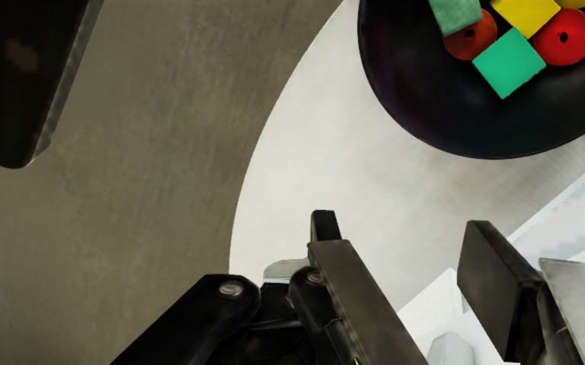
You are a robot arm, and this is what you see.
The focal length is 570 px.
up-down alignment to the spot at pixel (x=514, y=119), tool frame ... down 15 millimetres
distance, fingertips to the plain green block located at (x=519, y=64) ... 245 millimetres
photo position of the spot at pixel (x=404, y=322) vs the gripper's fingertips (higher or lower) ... lower
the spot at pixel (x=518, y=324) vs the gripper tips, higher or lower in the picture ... lower
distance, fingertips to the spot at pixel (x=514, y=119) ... 251 millimetres
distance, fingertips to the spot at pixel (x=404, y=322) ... 295 millimetres
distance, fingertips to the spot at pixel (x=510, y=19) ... 252 millimetres
